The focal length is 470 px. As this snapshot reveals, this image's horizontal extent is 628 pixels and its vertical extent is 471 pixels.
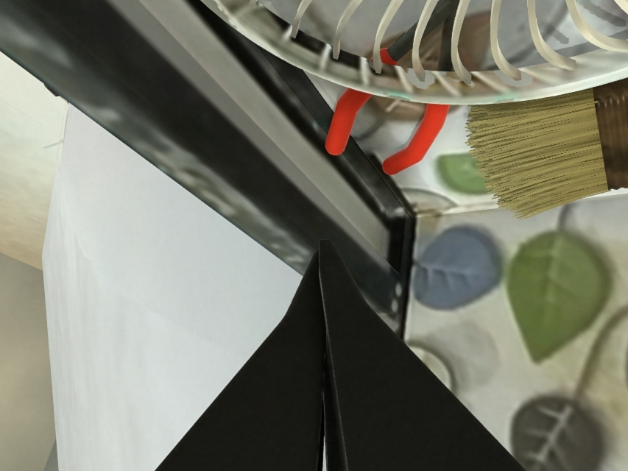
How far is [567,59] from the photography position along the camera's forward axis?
0.15 metres

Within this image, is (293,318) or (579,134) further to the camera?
(579,134)

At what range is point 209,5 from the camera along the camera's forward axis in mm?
139

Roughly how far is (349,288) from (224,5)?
0.10 metres

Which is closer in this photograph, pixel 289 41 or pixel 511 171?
pixel 289 41

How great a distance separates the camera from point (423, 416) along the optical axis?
57 mm

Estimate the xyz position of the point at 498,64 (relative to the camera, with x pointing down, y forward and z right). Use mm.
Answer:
(-52, 142, 56)

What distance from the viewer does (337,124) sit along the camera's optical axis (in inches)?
7.77

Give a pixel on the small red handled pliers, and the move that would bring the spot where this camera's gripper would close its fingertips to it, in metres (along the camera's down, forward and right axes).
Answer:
[431, 118], offset (-0.054, 0.068, 0.045)

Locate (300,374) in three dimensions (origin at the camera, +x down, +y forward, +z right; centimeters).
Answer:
(2.0, 6.9, -0.2)

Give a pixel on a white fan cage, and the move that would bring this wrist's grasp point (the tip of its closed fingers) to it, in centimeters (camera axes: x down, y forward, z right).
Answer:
(313,51), offset (-6.8, 3.6, -0.3)

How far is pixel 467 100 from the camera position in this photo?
0.540 ft

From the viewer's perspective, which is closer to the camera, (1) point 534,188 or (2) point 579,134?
(2) point 579,134

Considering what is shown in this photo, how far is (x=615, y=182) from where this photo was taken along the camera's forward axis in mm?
197

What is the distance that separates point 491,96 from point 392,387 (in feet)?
0.43

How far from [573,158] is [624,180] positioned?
27 mm

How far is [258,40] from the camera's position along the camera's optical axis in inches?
5.88

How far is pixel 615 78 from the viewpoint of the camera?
0.15 metres

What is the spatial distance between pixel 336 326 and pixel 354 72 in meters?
0.11
